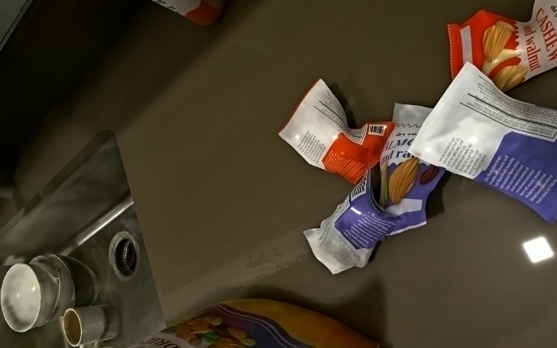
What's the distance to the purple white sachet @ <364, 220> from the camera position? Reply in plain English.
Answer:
Seen from the camera, the purple white sachet @ <364, 220> lies at a depth of 12.7 inches.
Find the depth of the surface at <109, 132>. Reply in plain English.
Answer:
From the viewpoint of this photo, the surface at <109, 132> is 25.6 inches away.
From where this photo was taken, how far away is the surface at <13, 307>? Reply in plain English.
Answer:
The camera is separated from the surface at <13, 307> by 38.7 inches.
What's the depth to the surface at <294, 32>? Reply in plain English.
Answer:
The depth at the surface at <294, 32> is 16.7 inches.
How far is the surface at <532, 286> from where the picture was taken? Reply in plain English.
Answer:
The distance between the camera and the surface at <532, 286> comes out to 11.1 inches.
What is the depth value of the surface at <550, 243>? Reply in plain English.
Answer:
The depth at the surface at <550, 243> is 10.9 inches.
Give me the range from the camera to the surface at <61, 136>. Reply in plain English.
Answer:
The distance between the lens and the surface at <61, 136> is 27.8 inches.
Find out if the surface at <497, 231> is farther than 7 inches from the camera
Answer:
Yes.
